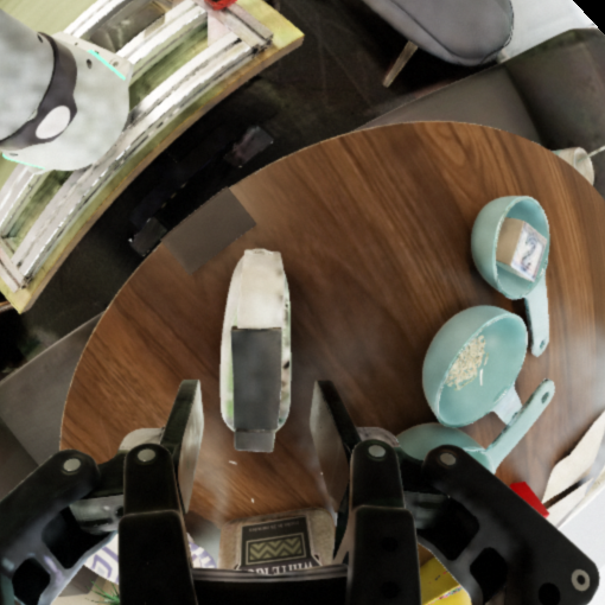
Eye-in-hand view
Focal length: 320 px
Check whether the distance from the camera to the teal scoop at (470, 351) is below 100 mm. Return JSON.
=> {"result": false}
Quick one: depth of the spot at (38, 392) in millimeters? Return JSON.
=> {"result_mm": 836}
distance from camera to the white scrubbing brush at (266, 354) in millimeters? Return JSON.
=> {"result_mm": 127}
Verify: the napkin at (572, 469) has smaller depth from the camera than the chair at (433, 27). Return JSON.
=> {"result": true}
